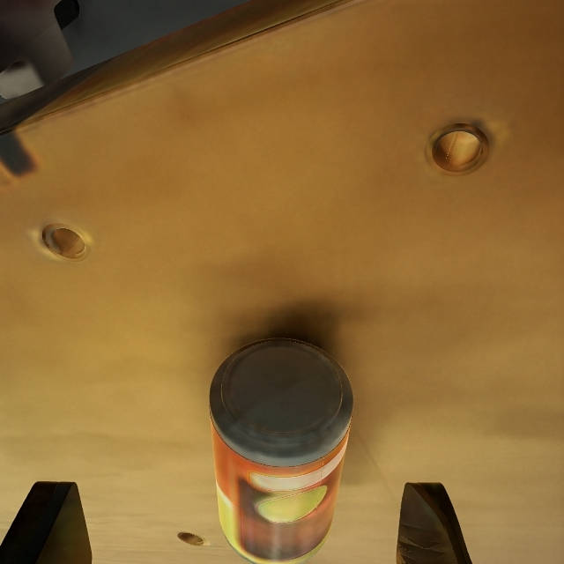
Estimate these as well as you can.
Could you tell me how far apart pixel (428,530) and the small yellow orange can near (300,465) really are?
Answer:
2.5 centimetres.
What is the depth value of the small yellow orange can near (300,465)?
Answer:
11.1 centimetres.
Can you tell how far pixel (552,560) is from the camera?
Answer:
16.9 centimetres.
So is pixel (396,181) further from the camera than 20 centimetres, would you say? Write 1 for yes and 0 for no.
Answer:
0
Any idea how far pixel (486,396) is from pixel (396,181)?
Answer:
5.7 centimetres.
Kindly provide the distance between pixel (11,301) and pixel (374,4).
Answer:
10.4 centimetres.
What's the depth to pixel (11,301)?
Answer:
13.9 centimetres.
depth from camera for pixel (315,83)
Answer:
8.9 centimetres.
